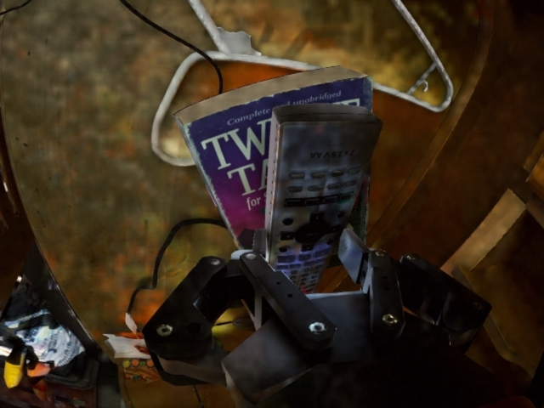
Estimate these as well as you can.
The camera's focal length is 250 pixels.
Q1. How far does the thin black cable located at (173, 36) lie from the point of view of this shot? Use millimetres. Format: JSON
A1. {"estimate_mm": 119}

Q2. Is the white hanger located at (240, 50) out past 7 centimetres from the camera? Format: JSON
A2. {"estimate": true}

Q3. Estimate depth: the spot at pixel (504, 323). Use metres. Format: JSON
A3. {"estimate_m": 0.096}

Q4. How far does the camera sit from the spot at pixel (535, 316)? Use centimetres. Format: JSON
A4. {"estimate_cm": 11.1}

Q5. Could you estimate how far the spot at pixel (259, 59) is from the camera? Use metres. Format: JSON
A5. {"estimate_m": 0.162}

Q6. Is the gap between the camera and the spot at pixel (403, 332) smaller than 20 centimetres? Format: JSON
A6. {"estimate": true}

